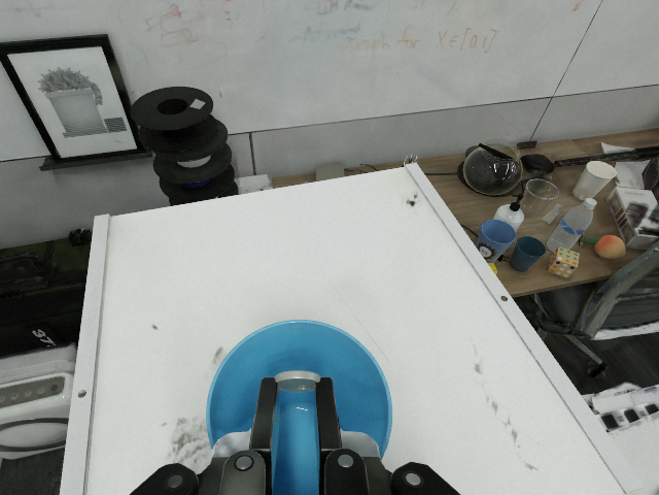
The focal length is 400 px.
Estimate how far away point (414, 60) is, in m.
1.209
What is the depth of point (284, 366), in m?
0.214
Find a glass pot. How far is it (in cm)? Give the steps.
Position in the image: (487, 180)
Opposite edges: (493, 139), (493, 194)
Size in the image = 194 - 139 = 55 px
Real size ≈ 18.9 cm
Depth = focal length · real size / size in the image = 400 · 18.9 / 55 = 137.5 cm
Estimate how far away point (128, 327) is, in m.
0.285
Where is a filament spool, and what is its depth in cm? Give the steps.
Position in the image: (216, 158)
Opposite edges: (157, 173), (226, 143)
Size in the image = √((226 - 157)² + (173 - 143)²) = 75 px
Real size ≈ 19.6 cm
Depth = focal length · real size / size in the image = 400 · 19.6 / 75 = 104.5 cm
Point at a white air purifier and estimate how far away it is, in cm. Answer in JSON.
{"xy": [34, 390], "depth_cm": 118.3}
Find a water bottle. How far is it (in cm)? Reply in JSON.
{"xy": [585, 211], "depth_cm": 109.0}
